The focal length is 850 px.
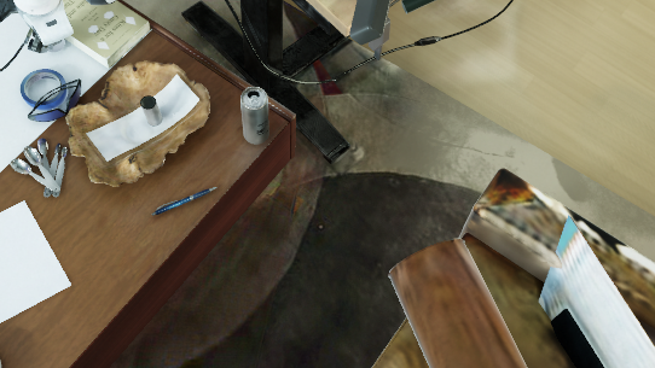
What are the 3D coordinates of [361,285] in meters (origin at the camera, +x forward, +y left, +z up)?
(2.191, -0.090, -0.263)

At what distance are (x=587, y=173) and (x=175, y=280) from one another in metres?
1.20

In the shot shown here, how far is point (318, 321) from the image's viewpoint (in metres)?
2.14

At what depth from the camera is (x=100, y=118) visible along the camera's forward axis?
6.115 feet

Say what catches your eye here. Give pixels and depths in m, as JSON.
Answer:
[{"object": "silver can", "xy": [256, 99], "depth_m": 1.761}, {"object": "white paper strip", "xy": [121, 135], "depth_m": 1.859}]

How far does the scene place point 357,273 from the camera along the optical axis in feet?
7.23

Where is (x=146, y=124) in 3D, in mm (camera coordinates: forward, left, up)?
(1886, 391, 129)

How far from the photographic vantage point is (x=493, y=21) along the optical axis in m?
2.58

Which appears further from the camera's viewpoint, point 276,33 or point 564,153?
point 564,153

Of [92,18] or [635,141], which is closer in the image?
[92,18]

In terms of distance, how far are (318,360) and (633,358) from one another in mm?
811

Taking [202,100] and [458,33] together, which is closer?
[202,100]

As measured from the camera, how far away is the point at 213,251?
7.259ft

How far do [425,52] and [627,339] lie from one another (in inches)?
47.49

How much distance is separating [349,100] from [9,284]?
1.08 m

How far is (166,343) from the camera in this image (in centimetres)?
210.4

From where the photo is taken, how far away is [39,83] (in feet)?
6.33

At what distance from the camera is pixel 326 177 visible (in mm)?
2320
